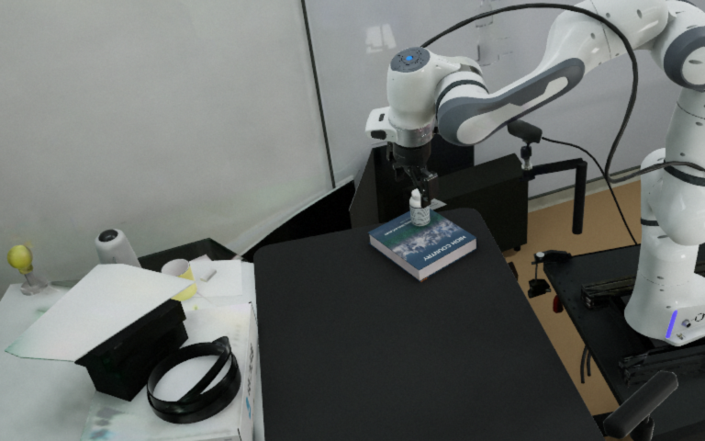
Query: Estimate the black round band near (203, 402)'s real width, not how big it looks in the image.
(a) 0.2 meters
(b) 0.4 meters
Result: (a) 0.2 meters
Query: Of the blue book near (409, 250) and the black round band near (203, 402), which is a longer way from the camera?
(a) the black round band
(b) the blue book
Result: (b) the blue book
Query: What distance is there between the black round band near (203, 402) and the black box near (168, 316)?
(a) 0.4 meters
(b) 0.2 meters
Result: (b) 0.2 meters
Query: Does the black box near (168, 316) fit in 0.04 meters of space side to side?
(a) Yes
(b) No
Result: (b) No
